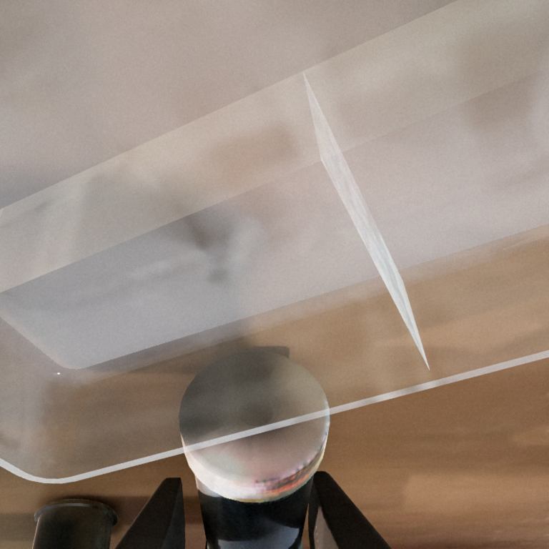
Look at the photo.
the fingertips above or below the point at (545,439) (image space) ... below
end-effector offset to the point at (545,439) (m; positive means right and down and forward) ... [+0.060, -0.004, +0.008]
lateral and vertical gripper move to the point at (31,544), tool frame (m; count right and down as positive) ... [-0.051, +0.033]
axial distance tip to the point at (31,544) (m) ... 0.023
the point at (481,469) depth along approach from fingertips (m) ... 0.012
